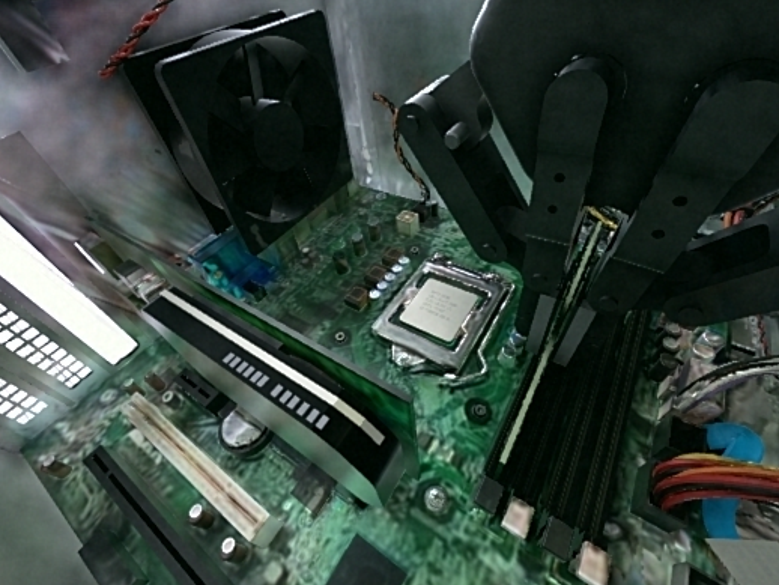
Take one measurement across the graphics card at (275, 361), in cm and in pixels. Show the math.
True size ≈ 16.1 cm
Opposite edges: (87, 216), (420, 474)
Size in the image = √((420 - 87)² + (474 - 216)²) = 421 px
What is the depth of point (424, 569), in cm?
11.3
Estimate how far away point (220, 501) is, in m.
0.120
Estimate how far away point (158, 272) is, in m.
0.135
